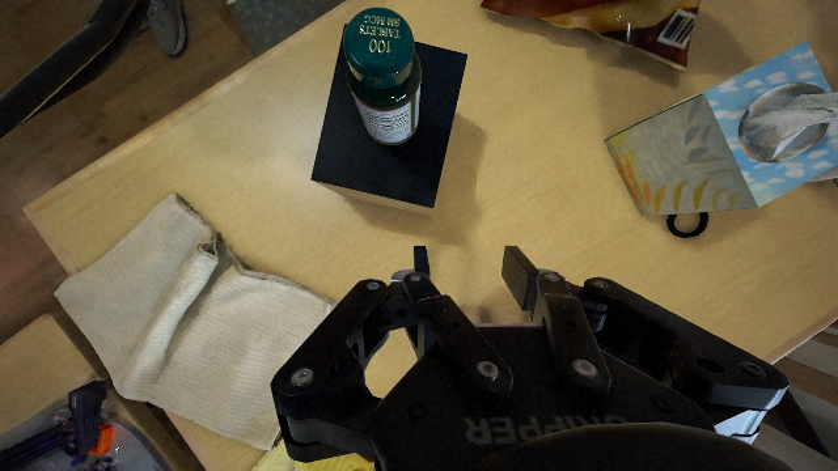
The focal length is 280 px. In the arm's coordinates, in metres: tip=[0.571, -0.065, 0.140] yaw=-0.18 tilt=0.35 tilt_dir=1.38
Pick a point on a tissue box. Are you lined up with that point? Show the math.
Tissue box: pixel (746, 136)
Spot straight below the gripper: (434, 243)
Error right in the image ≈ 0.281 m
Error up in the image ≈ 0.103 m
Image right, in the arm's axes = (cos(yaw), sin(yaw)) = (cos(-0.18), sin(-0.18)) = (0.984, -0.179)
Image up, in the arm's axes = (-sin(yaw), cos(yaw)) = (0.179, 0.984)
Move = error right × image right + error up × image up = 0.281 × (0.984, -0.179) + 0.103 × (0.179, 0.984) = (0.295, 0.051) m
New position = tip + move = (0.571, -0.065) + (0.295, 0.051) = (0.866, -0.014) m
Length of the move = √(0.295² + 0.051²) = 0.299 m
Lined up (within 0.02 m)? 0.299 ≥ 0.02, so no
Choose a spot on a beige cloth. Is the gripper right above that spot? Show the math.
Beige cloth: pixel (160, 296)
Spot straight below the gripper: (434, 243)
Error right in the image ≈ -0.356 m
Error up in the image ≈ -0.065 m
Image right, in the arm's axes = (cos(yaw), sin(yaw)) = (cos(-0.18), sin(-0.18)) = (0.984, -0.179)
Image up, in the arm's axes = (-sin(yaw), cos(yaw)) = (0.179, 0.984)
Move = error right × image right + error up × image up = -0.356 × (0.984, -0.179) + (-0.065) × (0.179, 0.984) = (-0.362, 0.000) m
New position = tip + move = (0.571, -0.065) + (-0.362, 0.000) = (0.209, -0.065) m
Length of the move = √((-0.362)² + 0.000²) = 0.362 m
Lined up (within 0.02 m)? 0.362 ≥ 0.02, so no
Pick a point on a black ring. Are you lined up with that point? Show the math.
Black ring: pixel (703, 217)
Spot straight below the gripper: (434, 243)
Error right in the image ≈ 0.370 m
Error up in the image ≈ 0.033 m
Image right, in the arm's axes = (cos(yaw), sin(yaw)) = (cos(-0.18), sin(-0.18)) = (0.984, -0.179)
Image up, in the arm's axes = (-sin(yaw), cos(yaw)) = (0.179, 0.984)
Move = error right × image right + error up × image up = 0.370 × (0.984, -0.179) + 0.033 × (0.179, 0.984) = (0.370, -0.034) m
New position = tip + move = (0.571, -0.065) + (0.370, -0.034) = (0.941, -0.099) m
Length of the move = √(0.370² + (-0.034)²) = 0.372 m
Lined up (within 0.02 m)? 0.372 ≥ 0.02, so no
